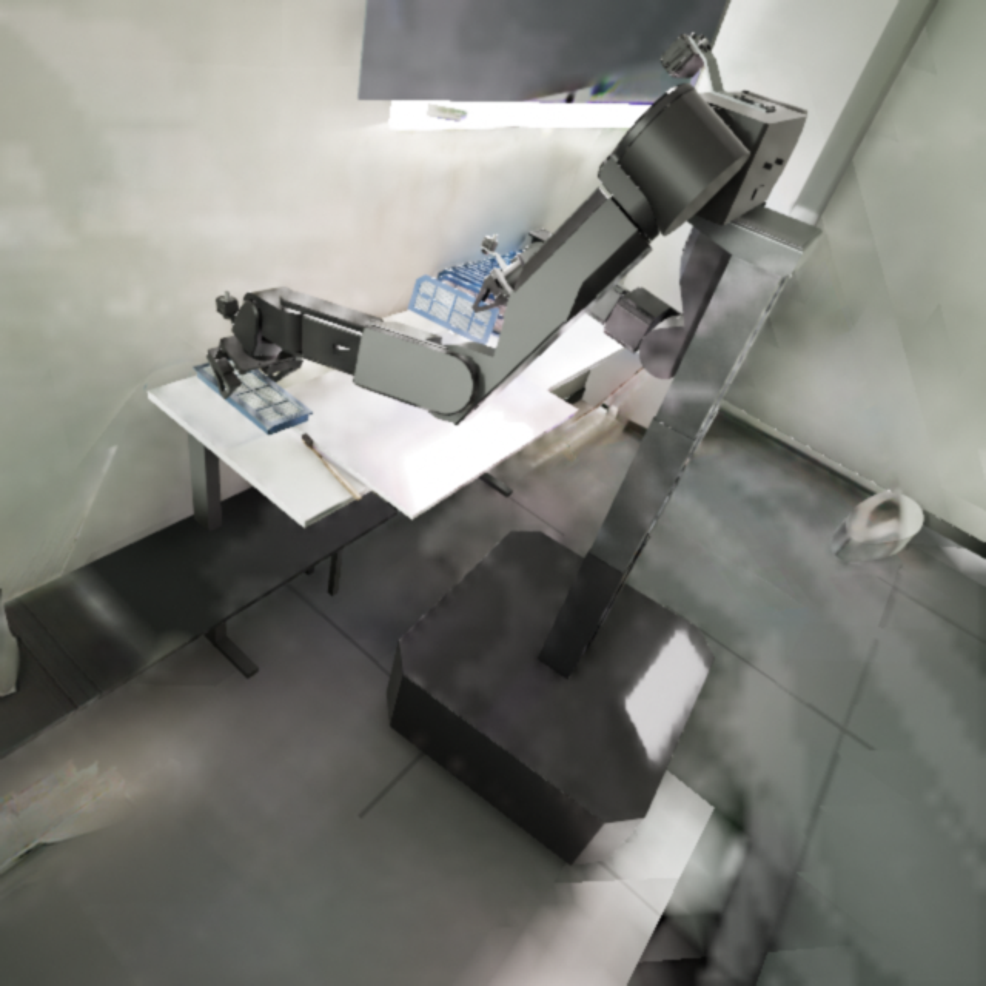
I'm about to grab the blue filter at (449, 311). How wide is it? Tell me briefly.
I'd put it at 0.09 m.
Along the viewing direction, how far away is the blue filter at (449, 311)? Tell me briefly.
That's 1.43 m.
